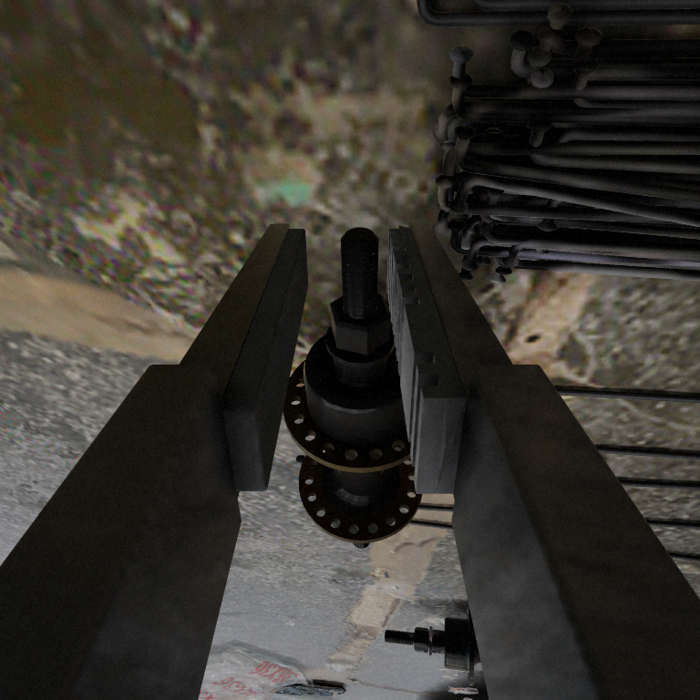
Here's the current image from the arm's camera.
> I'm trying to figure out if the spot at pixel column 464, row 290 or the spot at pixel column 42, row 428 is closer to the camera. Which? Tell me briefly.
The spot at pixel column 464, row 290, I think.
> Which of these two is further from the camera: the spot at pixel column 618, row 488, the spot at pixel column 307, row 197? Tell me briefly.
The spot at pixel column 307, row 197, I'd say.
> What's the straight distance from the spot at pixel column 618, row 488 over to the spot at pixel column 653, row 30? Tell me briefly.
They're about 91 mm apart.
